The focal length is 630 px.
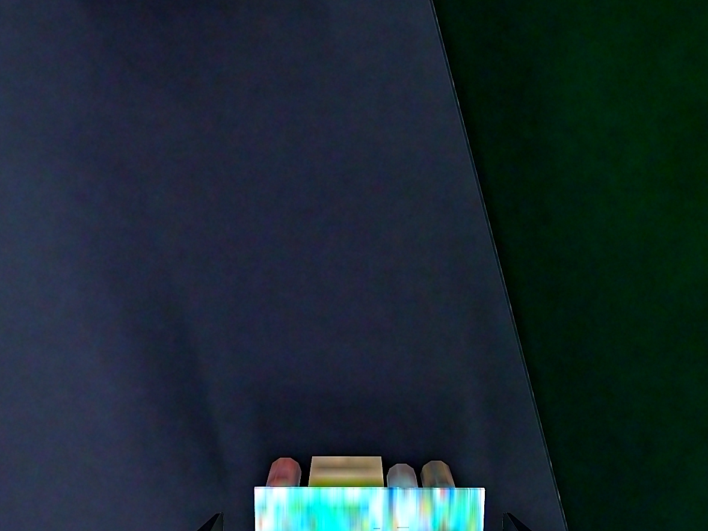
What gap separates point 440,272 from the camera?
17.9 centimetres

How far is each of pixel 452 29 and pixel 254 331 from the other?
10.8 centimetres

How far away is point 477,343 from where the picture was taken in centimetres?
18.3

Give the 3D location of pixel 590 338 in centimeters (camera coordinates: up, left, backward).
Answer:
(-2.4, -7.8, -20.8)

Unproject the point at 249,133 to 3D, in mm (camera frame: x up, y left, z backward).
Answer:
(36, 29, -172)

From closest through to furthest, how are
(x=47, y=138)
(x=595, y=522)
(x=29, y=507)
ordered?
(x=47, y=138) < (x=29, y=507) < (x=595, y=522)

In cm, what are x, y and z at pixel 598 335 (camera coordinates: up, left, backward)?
(-2.3, -8.1, -20.8)

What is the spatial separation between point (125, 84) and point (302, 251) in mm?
66

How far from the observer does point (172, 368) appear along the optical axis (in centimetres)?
18.4

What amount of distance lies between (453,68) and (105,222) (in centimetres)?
11.3

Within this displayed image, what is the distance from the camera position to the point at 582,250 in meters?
0.203

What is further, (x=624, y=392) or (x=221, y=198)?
(x=624, y=392)

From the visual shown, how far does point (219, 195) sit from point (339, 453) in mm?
84

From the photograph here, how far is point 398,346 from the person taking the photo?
0.183m

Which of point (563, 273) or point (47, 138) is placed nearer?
point (47, 138)

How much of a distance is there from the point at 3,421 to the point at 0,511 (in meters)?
0.030

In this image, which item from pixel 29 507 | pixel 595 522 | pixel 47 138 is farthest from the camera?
pixel 595 522

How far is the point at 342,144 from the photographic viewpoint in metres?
0.172

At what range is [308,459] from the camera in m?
0.190

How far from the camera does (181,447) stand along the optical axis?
7.44 inches

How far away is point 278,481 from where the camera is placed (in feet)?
0.566

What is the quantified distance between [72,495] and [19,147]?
105 mm
